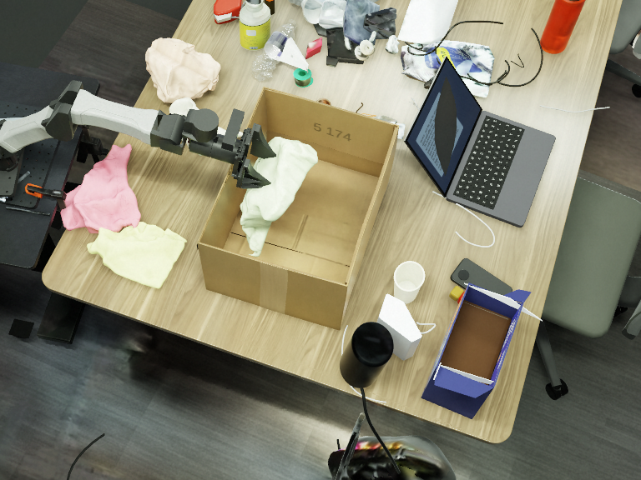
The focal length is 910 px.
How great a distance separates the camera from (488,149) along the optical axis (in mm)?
2491

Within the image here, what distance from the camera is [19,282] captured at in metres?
3.023

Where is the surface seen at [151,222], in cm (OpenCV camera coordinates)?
(-44.1, -4.7, 237.0)

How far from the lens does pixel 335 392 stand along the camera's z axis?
288.5 cm

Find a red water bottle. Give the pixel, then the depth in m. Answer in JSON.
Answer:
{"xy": [554, 27], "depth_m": 2.576}

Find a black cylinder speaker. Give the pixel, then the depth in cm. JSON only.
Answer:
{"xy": [356, 372], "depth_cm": 209.7}

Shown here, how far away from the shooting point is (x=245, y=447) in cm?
279.4

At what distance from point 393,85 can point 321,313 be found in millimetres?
774

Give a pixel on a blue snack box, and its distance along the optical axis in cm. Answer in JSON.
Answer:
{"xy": [478, 357], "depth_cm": 207.2}

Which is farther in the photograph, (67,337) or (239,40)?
(67,337)

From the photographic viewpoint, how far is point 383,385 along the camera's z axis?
218.7 centimetres

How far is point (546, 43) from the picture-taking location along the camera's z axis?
2.648 metres

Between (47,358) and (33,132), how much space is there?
1.035m

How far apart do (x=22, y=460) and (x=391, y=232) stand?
134.1cm

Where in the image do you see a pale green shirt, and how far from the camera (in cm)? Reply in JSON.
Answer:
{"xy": [272, 207], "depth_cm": 200.5}

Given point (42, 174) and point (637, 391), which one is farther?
point (637, 391)

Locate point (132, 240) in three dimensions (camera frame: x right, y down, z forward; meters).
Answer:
(-0.475, 0.001, 2.294)

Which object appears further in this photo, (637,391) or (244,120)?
(637,391)

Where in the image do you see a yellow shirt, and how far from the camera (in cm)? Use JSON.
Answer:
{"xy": [135, 259], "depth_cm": 228.9}

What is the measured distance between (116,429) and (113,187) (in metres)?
0.851

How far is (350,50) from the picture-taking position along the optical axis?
2.636m

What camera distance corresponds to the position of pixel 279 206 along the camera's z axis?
2004 millimetres

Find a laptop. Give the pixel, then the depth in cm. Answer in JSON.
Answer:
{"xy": [473, 147], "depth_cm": 249.2}
